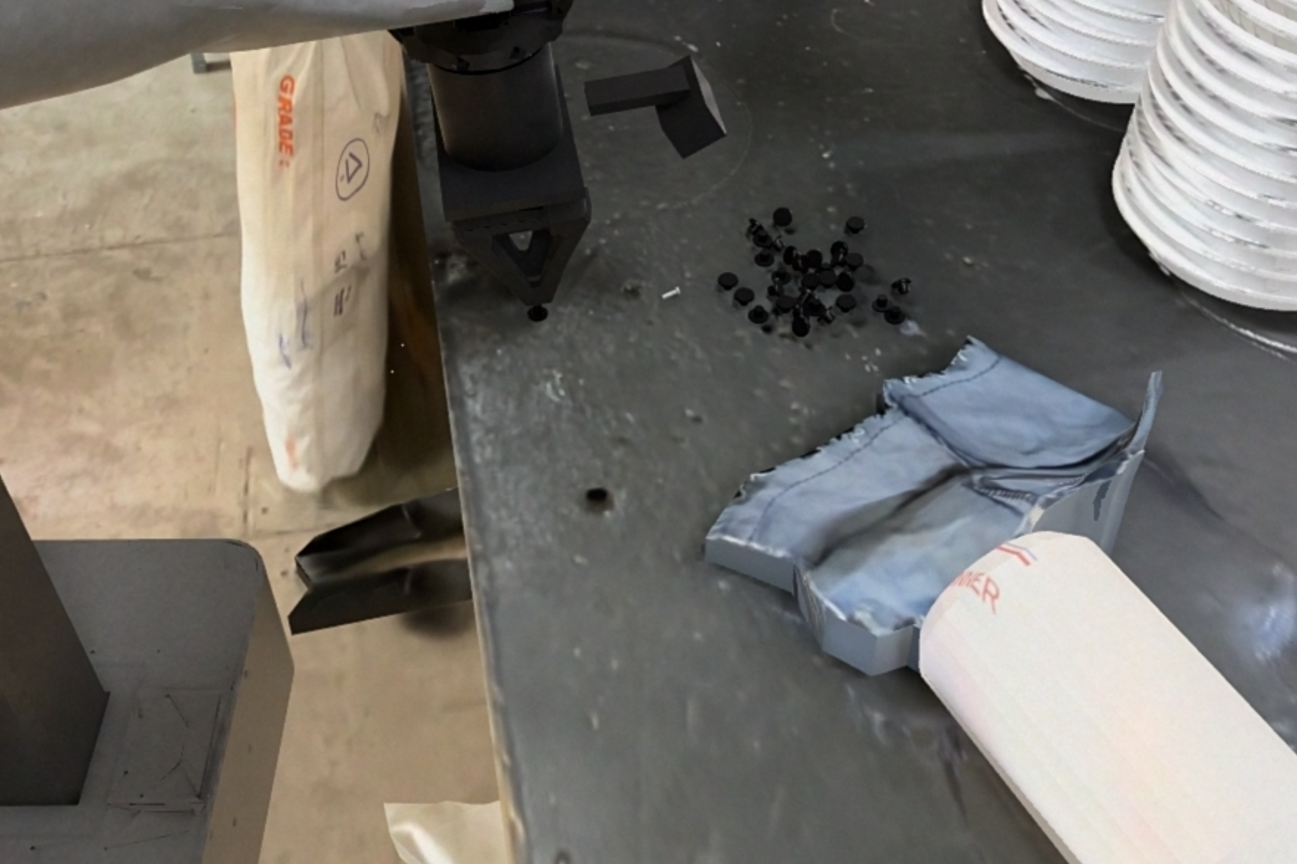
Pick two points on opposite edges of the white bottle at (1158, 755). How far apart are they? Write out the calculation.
True size ≈ 8.5 cm
Endpoints: (1051, 840), (1237, 693)
Size in pixels = sqrt((1237 - 1051)^2 + (840 - 693)^2) = 237 px
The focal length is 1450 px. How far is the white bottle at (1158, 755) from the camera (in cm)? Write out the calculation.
Depth = focal length * true size / size in pixels = 1450 * 8.5 / 237 = 52.0 cm
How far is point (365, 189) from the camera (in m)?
1.626
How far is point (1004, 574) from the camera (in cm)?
55.5
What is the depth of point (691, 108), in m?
0.680
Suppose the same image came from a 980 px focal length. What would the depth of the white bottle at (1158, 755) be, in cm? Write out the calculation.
Depth = focal length * true size / size in pixels = 980 * 8.5 / 237 = 35.1 cm
